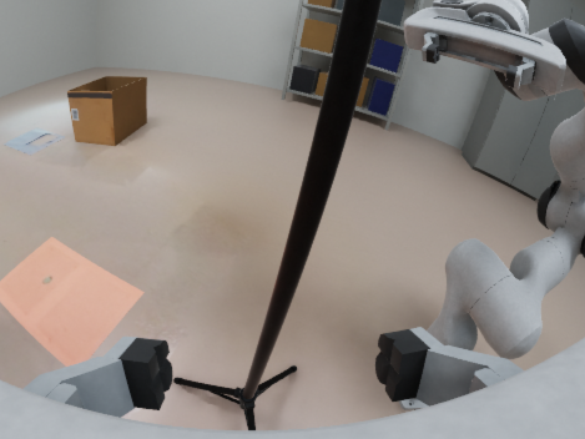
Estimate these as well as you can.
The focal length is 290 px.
(1) Could you estimate how far the brown cardboard box at (125, 109) is from the camera?
Options: 49cm | 79cm | 204cm | 127cm
Solution: 127cm
(2) Give the depth of the black stand at (363, 11) relative to the camera.
Options: 8cm | 4cm | 5cm | 12cm
Solution: 12cm
(3) depth of point (449, 247) relative to point (505, 291), how much more
Options: 50cm | 77cm
Solution: 77cm
